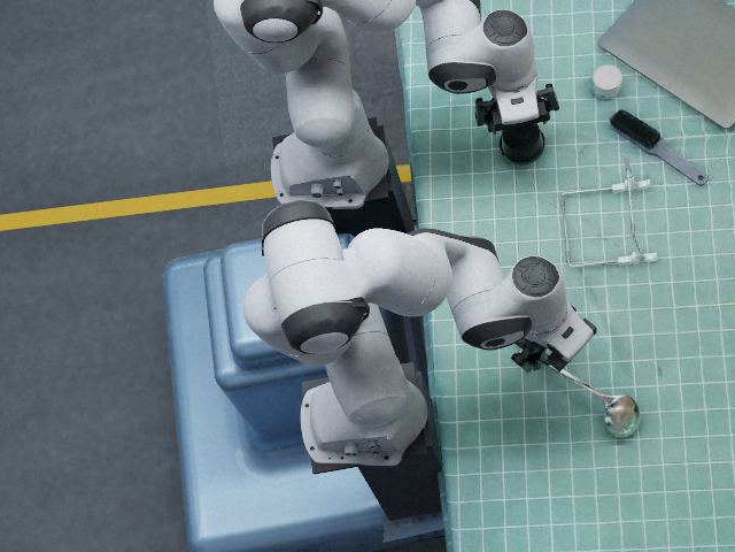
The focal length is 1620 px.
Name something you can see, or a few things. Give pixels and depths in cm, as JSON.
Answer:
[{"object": "ladle", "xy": [627, 421], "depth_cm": 272.6}, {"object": "brush", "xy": [620, 121], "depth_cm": 296.6}, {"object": "closed laptop", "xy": [708, 56], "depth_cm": 299.7}]

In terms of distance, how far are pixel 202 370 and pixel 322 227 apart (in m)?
1.249

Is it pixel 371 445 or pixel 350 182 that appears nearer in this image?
pixel 371 445

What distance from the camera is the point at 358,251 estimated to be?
87.59 inches

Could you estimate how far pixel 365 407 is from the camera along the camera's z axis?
2.459 m

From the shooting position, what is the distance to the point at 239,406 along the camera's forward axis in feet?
10.090

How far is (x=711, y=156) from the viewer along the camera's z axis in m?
2.935

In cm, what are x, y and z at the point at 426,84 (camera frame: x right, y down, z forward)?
(11.3, -36.5, 308.7)

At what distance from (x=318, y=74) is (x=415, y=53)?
0.478 meters

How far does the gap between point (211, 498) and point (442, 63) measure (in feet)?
3.680

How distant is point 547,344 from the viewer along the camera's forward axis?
2.570m

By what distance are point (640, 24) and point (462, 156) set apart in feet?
1.381

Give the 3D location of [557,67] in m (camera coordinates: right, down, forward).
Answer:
(0.359, -0.393, 3.056)

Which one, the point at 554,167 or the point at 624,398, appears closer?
the point at 624,398

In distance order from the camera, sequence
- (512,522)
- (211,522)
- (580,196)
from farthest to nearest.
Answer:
1. (211,522)
2. (580,196)
3. (512,522)

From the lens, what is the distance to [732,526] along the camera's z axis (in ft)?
8.776

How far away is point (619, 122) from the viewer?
9.729 feet

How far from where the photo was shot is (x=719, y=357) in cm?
278.9
